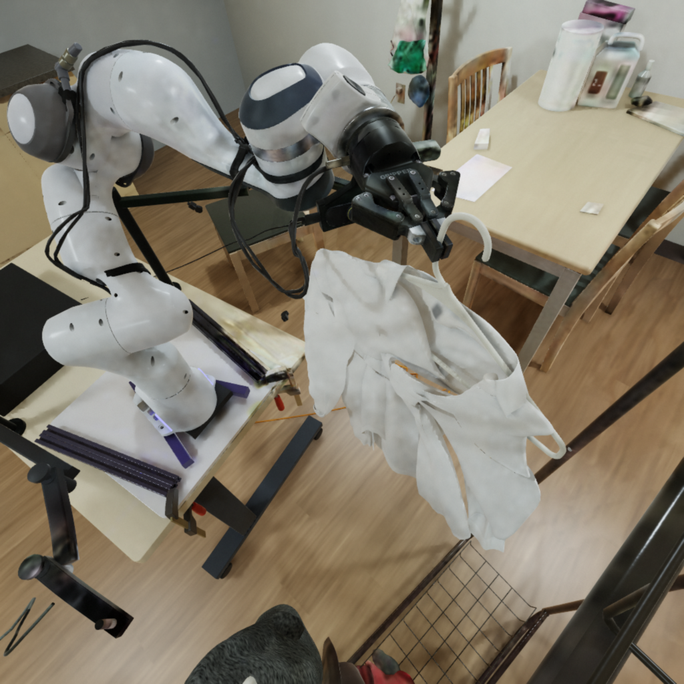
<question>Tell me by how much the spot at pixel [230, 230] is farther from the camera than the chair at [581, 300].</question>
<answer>0.48 metres</answer>
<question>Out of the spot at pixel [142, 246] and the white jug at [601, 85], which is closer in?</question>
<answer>the spot at pixel [142, 246]</answer>
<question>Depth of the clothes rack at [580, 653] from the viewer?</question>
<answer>0.12 metres</answer>
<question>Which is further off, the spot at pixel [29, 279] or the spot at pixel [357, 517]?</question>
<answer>the spot at pixel [357, 517]</answer>
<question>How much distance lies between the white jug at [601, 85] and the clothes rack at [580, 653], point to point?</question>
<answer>2.26 metres</answer>
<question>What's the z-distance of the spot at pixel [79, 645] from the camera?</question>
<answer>1.37 metres</answer>
